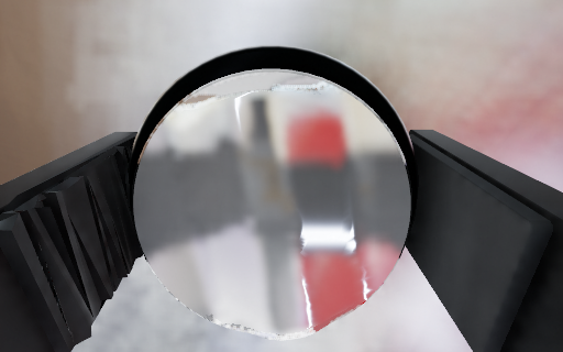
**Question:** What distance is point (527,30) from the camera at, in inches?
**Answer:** about 4.2 in

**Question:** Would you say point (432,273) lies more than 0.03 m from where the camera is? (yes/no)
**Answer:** yes

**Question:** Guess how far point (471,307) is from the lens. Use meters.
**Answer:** about 0.050 m

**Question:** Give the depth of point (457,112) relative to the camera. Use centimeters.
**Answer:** about 11.7 cm

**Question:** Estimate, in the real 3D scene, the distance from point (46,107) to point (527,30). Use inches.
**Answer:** about 7.9 in

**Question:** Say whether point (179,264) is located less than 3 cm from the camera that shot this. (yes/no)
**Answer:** no

